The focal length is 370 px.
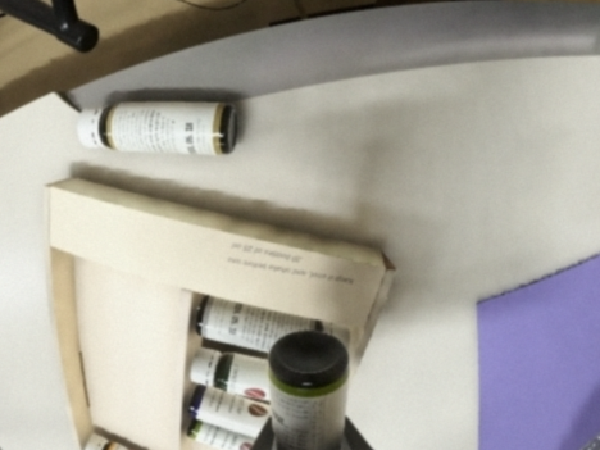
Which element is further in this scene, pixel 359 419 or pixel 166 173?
pixel 359 419

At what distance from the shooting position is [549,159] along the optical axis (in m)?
0.17

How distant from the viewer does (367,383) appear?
21.7cm

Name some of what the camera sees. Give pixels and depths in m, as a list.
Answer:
- vial [308,413]: 0.094 m

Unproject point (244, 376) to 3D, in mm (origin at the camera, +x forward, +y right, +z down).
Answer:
(189, -30, 83)

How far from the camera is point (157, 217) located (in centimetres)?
16.1

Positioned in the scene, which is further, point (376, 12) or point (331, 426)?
point (376, 12)

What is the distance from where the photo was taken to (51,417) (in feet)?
0.84

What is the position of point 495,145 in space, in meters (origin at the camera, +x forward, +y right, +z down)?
(0.168, 0.100, -0.040)

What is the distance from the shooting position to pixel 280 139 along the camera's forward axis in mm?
173

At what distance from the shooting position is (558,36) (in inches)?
5.84

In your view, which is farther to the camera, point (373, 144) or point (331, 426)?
point (373, 144)

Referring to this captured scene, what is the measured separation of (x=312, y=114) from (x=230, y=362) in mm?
138

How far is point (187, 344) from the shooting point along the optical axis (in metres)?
0.18

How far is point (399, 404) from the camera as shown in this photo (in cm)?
22.3

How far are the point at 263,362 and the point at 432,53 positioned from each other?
185 millimetres

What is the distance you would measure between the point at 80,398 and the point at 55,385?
3.8cm

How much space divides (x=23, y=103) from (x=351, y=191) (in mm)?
1155
